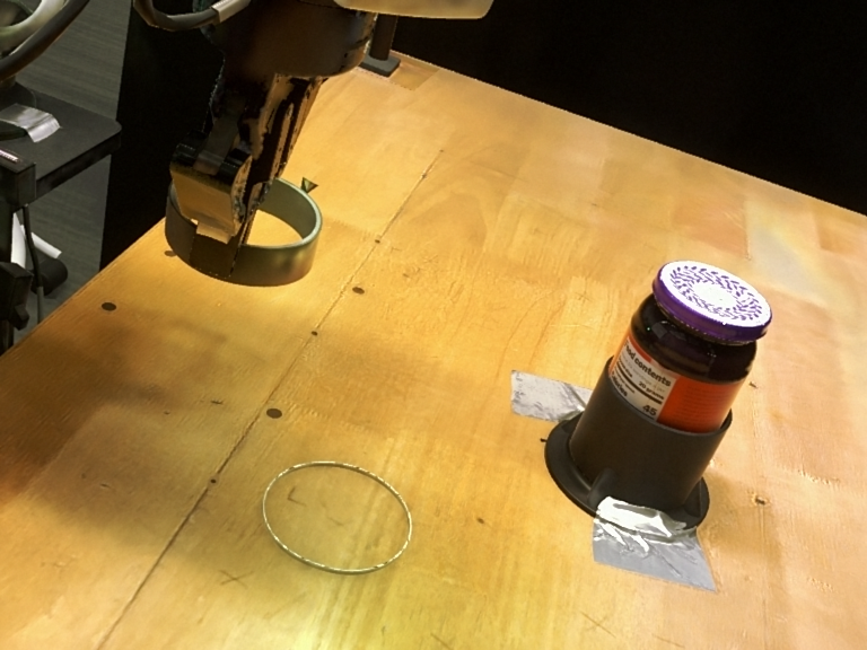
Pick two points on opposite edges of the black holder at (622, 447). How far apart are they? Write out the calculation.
Actual size ≈ 9.5 cm
Opposite edges: (565, 419), (705, 481)
Size in the image = √((705 − 565)² + (481 − 419)²) = 153 px
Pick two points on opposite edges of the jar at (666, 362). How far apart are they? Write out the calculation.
Actual size ≈ 7.0 cm
Opposite edges: (620, 341), (737, 395)
Size in the image = √((737 − 620)² + (395 − 341)²) = 129 px
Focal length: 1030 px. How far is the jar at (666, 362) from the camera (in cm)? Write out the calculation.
Depth = focal length × actual size / size in the image = 1030 × 7.0 / 129 = 55.9 cm
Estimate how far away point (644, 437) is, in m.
0.57
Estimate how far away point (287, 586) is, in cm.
49.0
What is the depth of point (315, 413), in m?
0.60
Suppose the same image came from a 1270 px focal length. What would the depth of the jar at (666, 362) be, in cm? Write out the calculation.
Depth = focal length × actual size / size in the image = 1270 × 7.0 / 129 = 68.9 cm
